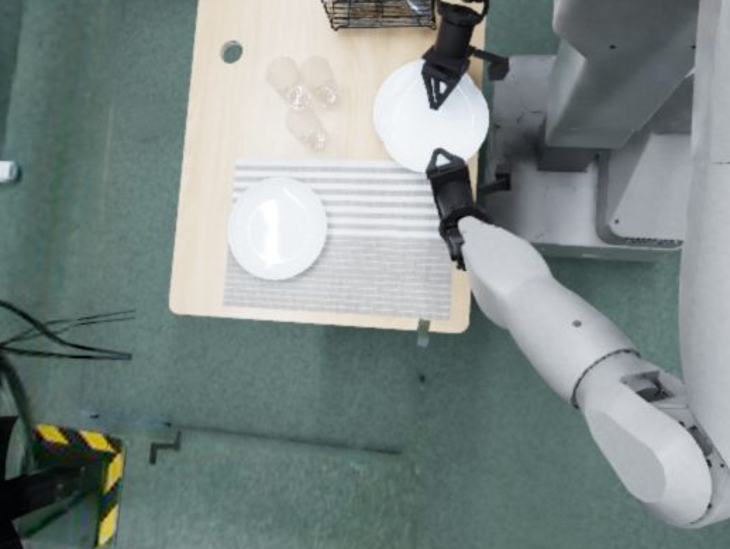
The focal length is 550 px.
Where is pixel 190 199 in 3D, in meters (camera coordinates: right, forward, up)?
(-0.358, 1.131, 0.153)

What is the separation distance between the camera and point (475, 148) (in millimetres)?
1011

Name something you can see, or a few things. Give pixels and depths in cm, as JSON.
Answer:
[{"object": "black wire cutlery basket", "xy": [364, 23], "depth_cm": 110.1}, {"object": "white plate", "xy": [275, 218], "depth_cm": 108.9}, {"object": "clear glass", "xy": [320, 89], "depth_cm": 100.6}]

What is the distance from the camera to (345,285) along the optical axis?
41.55 inches

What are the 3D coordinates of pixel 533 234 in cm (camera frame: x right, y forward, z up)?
(43.0, 141.9, 10.1)

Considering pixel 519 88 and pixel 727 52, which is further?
pixel 519 88

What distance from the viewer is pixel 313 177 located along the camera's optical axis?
1091 mm

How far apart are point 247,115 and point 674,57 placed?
75.9 centimetres

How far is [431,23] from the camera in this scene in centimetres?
105.6

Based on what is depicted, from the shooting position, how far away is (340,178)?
1.082m

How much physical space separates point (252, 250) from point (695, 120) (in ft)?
2.621

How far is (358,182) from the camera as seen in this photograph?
42.31 inches

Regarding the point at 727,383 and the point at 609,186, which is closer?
the point at 727,383

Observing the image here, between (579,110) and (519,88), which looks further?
(519,88)

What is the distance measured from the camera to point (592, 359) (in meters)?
0.607

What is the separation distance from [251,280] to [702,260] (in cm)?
80.9

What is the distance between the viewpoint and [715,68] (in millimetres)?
425

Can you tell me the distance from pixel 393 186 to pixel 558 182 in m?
0.576
